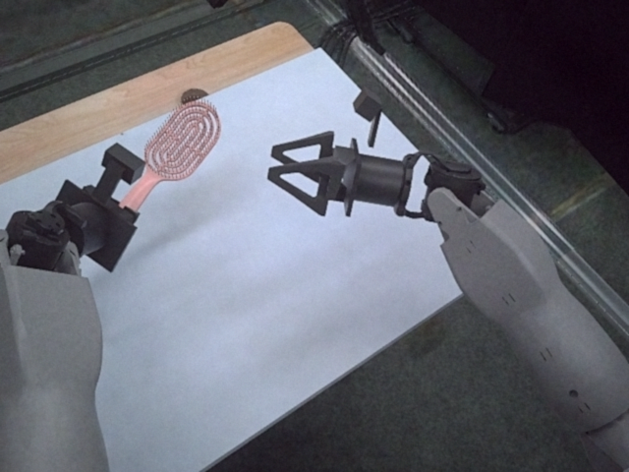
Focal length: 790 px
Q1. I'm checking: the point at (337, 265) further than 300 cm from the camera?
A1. no

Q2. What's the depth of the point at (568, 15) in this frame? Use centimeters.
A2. Around 186.2 cm.

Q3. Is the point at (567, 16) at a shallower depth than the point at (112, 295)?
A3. no

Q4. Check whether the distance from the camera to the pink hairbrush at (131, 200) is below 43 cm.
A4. no

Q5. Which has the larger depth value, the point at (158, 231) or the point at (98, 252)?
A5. That's the point at (158, 231).

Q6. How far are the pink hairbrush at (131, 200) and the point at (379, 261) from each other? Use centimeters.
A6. Just about 36.8 cm.

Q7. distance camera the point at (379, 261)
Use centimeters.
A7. About 115.3 cm.

